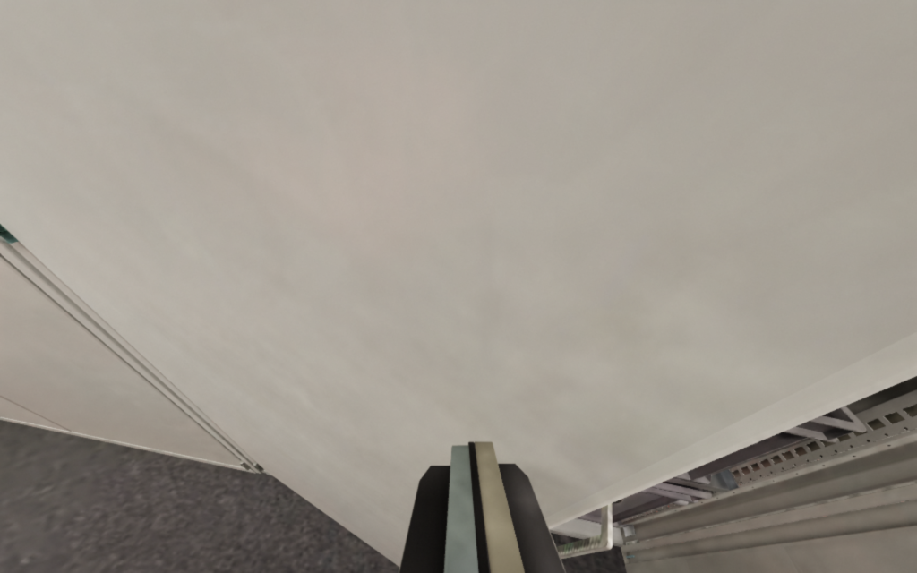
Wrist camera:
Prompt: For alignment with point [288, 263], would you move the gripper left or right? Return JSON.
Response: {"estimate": "left"}

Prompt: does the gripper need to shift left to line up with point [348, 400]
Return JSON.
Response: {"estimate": true}

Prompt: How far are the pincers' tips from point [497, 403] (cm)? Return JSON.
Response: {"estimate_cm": 2.1}

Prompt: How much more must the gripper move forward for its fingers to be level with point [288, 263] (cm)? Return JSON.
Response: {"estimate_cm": 1.9}

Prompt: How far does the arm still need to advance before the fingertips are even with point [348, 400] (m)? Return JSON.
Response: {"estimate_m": 0.071}

